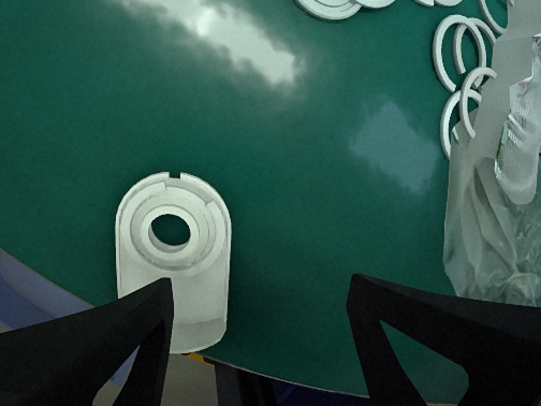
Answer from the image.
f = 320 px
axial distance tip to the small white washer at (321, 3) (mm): 61
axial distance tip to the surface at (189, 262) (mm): 47
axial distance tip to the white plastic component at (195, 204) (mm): 48
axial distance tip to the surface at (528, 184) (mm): 36
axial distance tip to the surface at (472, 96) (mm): 70
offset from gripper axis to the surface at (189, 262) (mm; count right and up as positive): [-30, -15]
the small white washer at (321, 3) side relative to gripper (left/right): right
